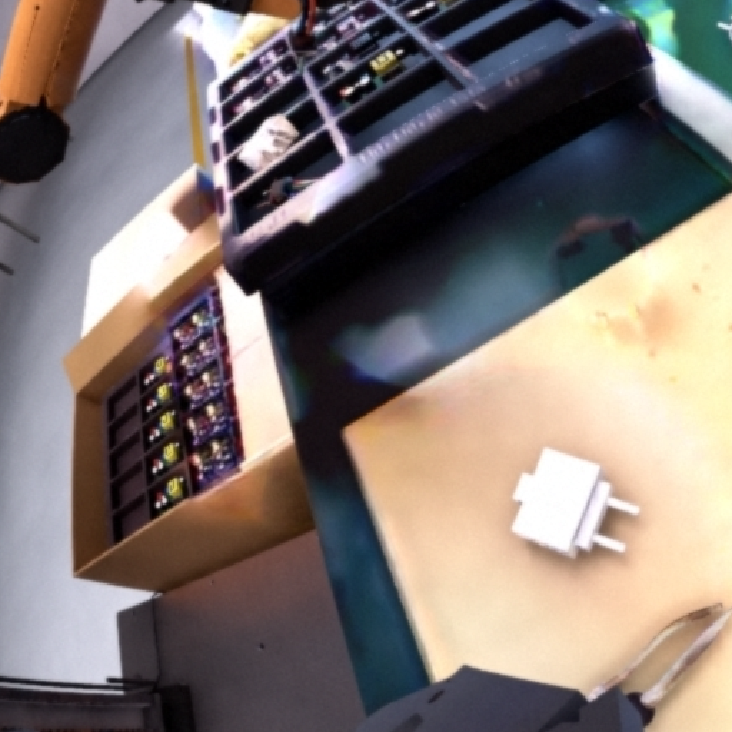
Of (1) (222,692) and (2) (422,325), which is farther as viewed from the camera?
(1) (222,692)

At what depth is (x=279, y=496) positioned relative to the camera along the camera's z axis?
0.767 meters

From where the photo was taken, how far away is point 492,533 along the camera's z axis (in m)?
0.274

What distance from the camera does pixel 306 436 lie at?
0.376 meters

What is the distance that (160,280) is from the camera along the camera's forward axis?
967 mm

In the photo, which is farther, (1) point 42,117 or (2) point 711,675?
(1) point 42,117

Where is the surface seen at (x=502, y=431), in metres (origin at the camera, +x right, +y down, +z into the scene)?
(0.078, 0.036, 0.298)

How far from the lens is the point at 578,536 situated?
0.759 ft

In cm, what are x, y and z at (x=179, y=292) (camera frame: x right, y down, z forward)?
(-34.2, -14.2, 95.1)

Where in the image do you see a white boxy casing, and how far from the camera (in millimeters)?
(562, 518), 232 millimeters

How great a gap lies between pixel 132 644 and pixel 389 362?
894 mm

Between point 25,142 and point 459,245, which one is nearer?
point 459,245

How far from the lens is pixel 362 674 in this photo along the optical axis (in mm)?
275

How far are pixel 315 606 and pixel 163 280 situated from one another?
0.648m

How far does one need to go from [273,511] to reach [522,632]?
60.6cm

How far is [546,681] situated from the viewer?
0.222m

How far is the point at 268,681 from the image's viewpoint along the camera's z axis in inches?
28.09

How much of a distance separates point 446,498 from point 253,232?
242 millimetres
